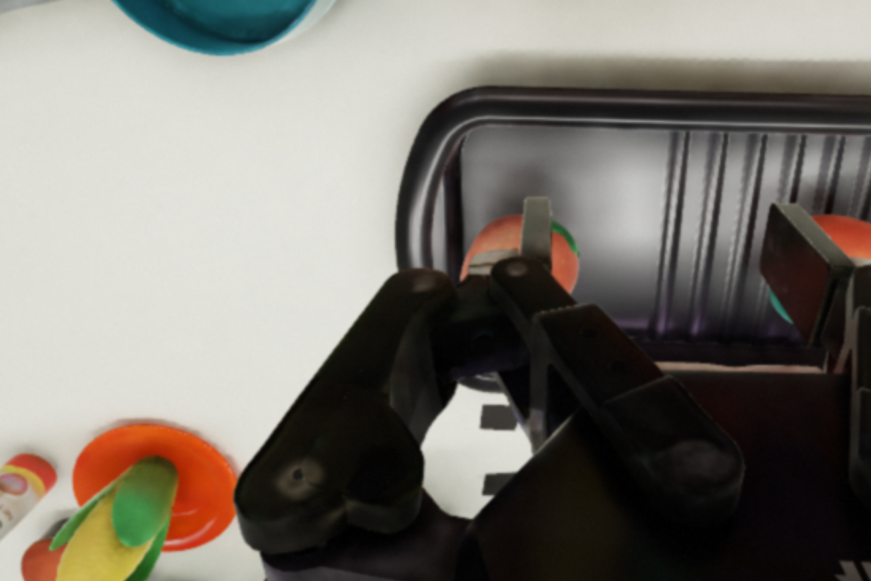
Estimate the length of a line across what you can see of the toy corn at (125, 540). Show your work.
True size ~ 5.5 cm
Opposite edges: (87, 502), (153, 568)
Size in the image = sqrt((153 - 87)**2 + (568 - 502)**2) = 93 px
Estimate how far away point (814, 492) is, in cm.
7.5
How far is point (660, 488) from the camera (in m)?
0.07
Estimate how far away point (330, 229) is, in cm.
30.4
